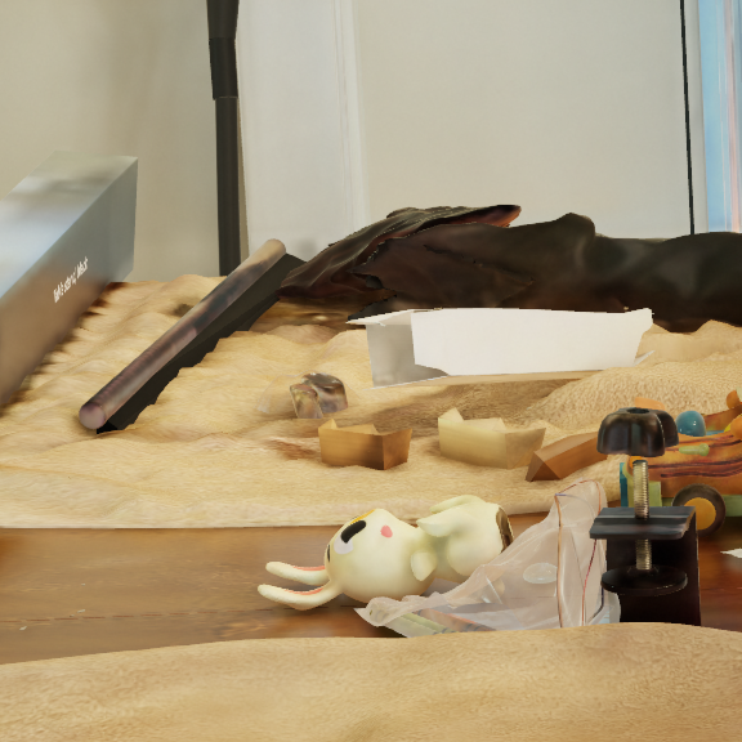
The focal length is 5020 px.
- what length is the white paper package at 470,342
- around 0.17 m
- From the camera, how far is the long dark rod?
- 3.21 m or so.
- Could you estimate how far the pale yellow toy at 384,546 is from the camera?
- Estimated at 2.62 m.
